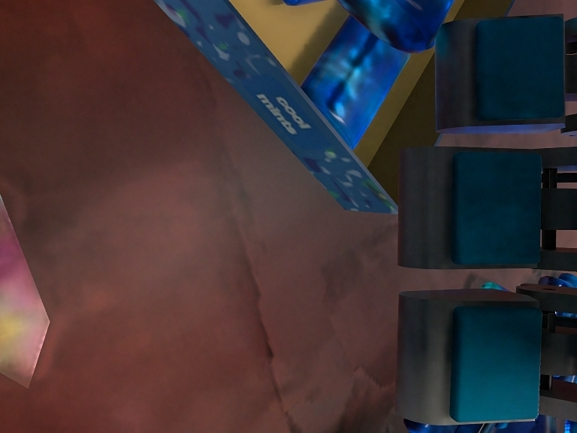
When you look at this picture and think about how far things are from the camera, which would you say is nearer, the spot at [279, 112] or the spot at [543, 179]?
the spot at [543, 179]
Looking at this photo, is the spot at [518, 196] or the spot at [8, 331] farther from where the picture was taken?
the spot at [8, 331]
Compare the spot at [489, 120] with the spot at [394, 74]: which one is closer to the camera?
the spot at [489, 120]
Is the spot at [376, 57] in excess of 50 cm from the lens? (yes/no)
no
